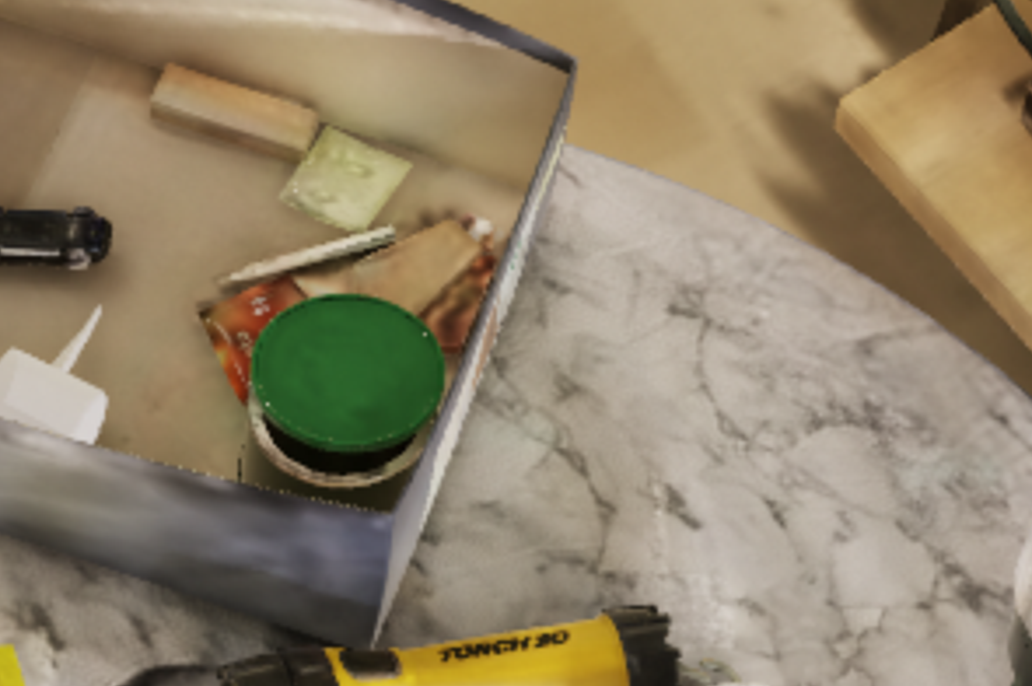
Input: How wide should I open the fingers to get around the green round lid at (355, 383) in m? Roughly is fine. Answer in JSON.
Output: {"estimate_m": 0.1}
Input: How far does the shoe box at (43, 8) lie from the point of view of this shot in m? Roughly is fine. Answer in JSON.
Output: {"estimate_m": 2.4}
